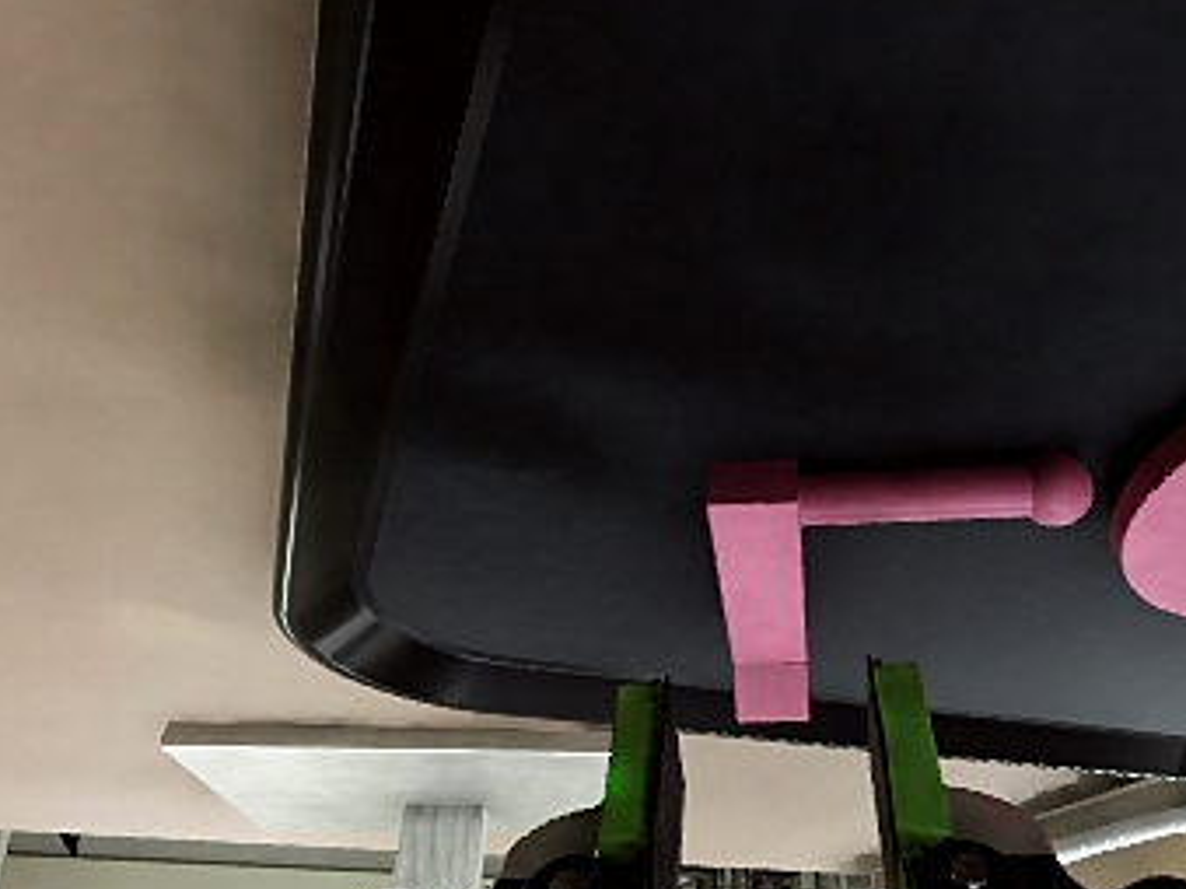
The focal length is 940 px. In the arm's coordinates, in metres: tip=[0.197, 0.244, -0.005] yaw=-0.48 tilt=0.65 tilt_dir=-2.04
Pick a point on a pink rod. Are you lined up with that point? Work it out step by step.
Pink rod: pixel (757, 533)
Where the gripper would land if lowered vertically: (761, 554)
Gap right in the image ~ -0.001 m
Gap up in the image ~ 0.006 m
Image right, in the arm's axes = (cos(yaw), sin(yaw)) = (cos(-0.48), sin(-0.48)) = (0.887, -0.462)
Image up, in the arm's axes = (-sin(yaw), cos(yaw)) = (0.462, 0.887)
Move = gap right * image right + gap up * image up = -0.001 * (0.887, -0.462) + 0.006 * (0.462, 0.887) = (0.002, 0.006) m
Target = tip + move = (0.197, 0.244) + (0.002, 0.006) = (0.199, 0.250) m
Length of the move = sqrt(0.002**2 + 0.006**2) = 0.006 m
Lined up (within 0.02 m)? 0.006 < 0.02, so yes
